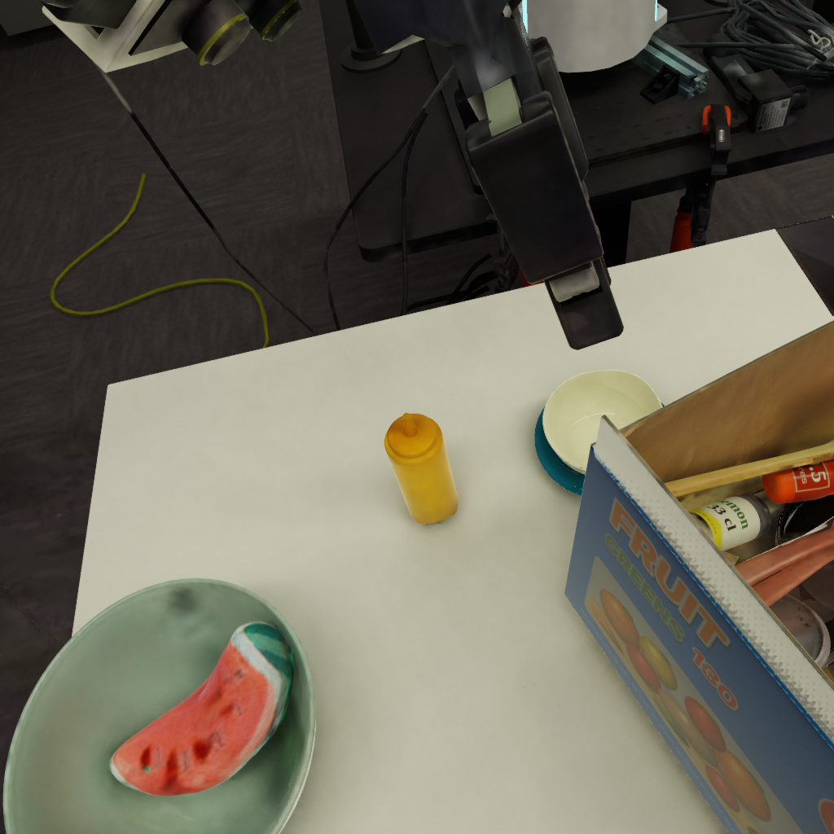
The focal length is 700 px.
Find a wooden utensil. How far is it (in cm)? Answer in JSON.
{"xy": [695, 487], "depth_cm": 35.2}
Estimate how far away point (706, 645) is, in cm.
28.3
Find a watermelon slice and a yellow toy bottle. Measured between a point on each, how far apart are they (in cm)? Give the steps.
Watermelon slice: at (261, 678), depth ~ 37.0 cm
Yellow toy bottle: at (429, 488), depth ~ 45.5 cm
Gap in the image plane ~ 12.9 cm
Depth gap = 45.5 - 37.0 = 8.5 cm
Total distance = sqrt(gap in the image plane**2 + depth gap**2) = sqrt(12.9**2 + 8.5**2) = 15.4 cm
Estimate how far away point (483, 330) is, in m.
0.598
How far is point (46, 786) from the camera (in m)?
0.376
